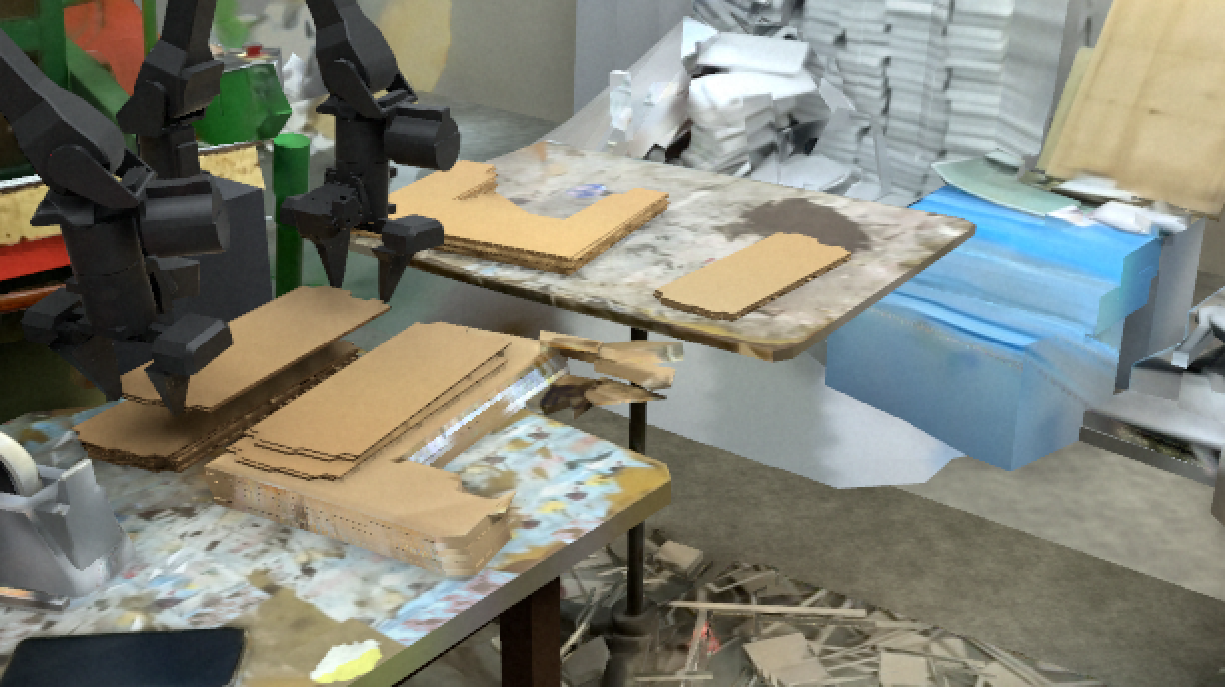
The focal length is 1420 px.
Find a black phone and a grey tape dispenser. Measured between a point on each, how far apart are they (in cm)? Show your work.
Black phone: at (40, 666), depth: about 105.0 cm
Grey tape dispenser: at (46, 534), depth: about 113.5 cm
Gap in the image plane: about 8.9 cm
Depth gap = 113.5 - 105.0 = 8.5 cm
Straight-line distance = sqrt(gap in the image plane^2 + depth gap^2) = sqrt(8.9^2 + 8.5^2) = 12.3 cm
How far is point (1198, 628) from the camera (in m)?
2.358
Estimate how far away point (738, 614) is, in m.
2.318
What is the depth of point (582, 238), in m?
1.893
